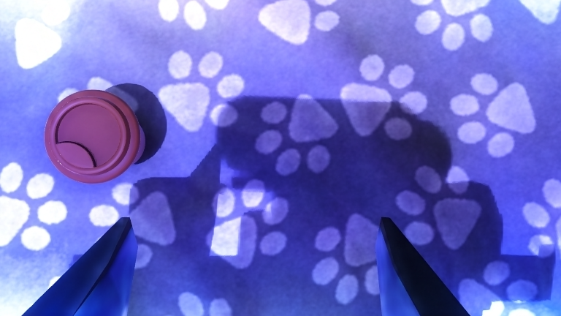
Looking at the image, how far left or right of the fingertips is point [413, 0]? Answer in millimeters.
right: 64 mm
What forward advance puts the fingertips level with point [443, 160]? Answer in millimeters.
83 mm
Along the approach vector, what's the offset from the TCP to point [413, 0]? Answer in millimeters.
133 mm
Tell me how much farther the gripper must advance to line up with point [470, 186]. Answer in millimeters.
76 mm
